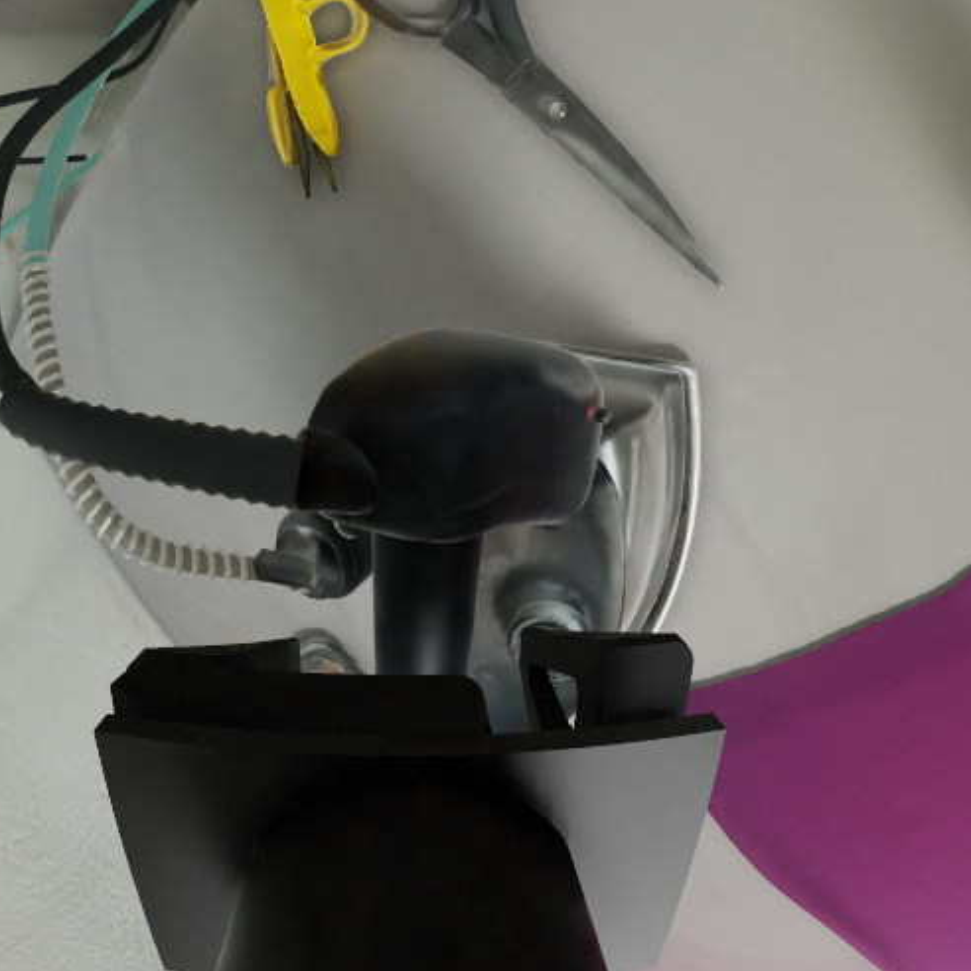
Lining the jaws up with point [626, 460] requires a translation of 7.0 centimetres right and 5.8 centimetres up.
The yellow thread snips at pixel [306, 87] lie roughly 23.2 centimetres from the fingertips.
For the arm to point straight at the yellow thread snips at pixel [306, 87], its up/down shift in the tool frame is 21.0 centimetres up.
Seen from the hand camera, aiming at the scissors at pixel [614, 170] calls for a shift up.
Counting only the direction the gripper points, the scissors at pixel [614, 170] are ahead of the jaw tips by 4.2 centimetres.
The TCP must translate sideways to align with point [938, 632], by 22.9 centimetres right.
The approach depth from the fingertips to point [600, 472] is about 0.8 centimetres.
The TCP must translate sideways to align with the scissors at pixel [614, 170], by 7.5 centimetres right.
